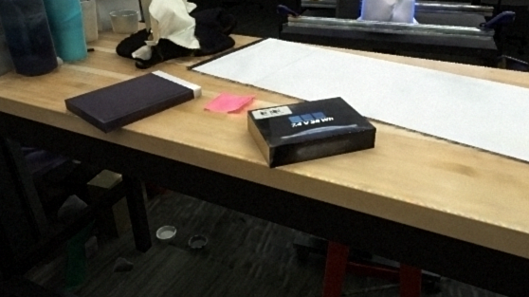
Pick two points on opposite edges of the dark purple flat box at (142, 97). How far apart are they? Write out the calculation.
Physical span ≈ 21.5 cm
Endpoints: (80, 118), (190, 83)
Span in the image = √((190 - 80)² + (118 - 83)²) = 115 px
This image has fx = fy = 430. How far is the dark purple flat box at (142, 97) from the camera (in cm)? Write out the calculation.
Depth = focal length × physical span / span in the image = 430 × 21.5 / 115 = 80.4 cm
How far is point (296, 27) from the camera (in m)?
1.315
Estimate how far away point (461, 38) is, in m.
1.138
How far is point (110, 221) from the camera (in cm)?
191.6
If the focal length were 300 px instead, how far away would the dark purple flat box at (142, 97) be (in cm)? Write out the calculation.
Depth = focal length × physical span / span in the image = 300 × 21.5 / 115 = 56.1 cm
